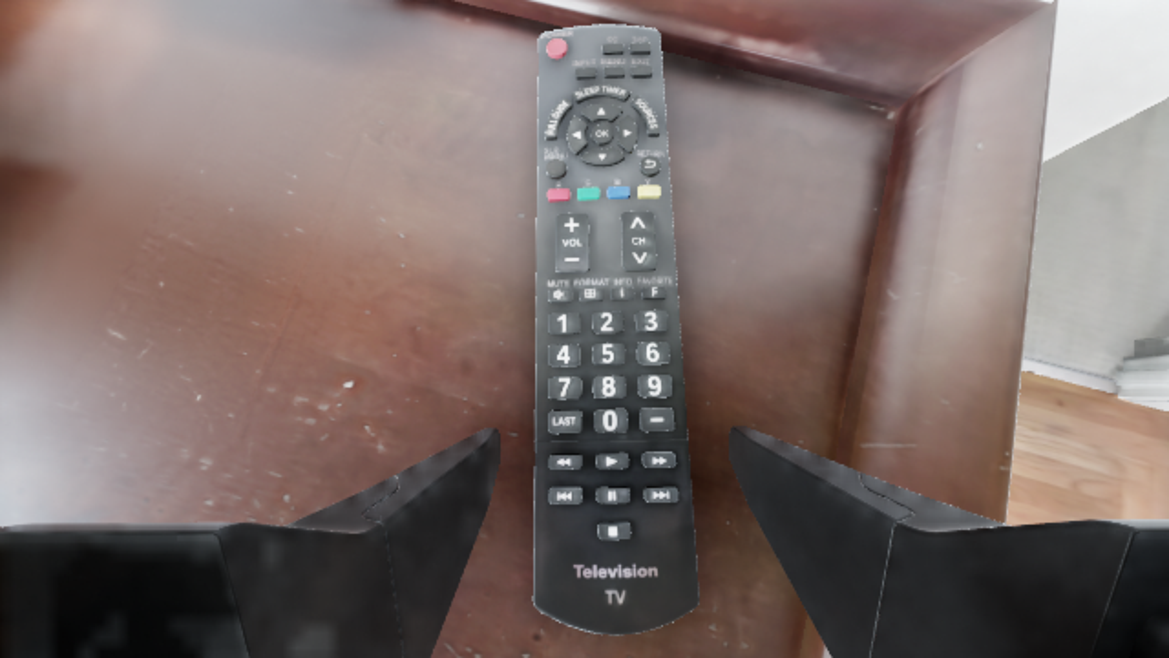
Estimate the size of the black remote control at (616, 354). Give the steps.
Real span: about 20.9 cm
Edges: (616, 25), (616, 635)
Span in the image = 635 - 25 = 610 px
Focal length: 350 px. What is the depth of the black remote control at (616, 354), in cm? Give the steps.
Distance = focal length * real span / span in the image = 350 * 20.9 / 610 = 12.0 cm
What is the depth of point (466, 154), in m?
0.159
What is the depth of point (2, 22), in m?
0.178
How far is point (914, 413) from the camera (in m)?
0.115
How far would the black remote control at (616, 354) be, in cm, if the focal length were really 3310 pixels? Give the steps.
Distance = focal length * real span / span in the image = 3310 * 20.9 / 610 = 113.4 cm
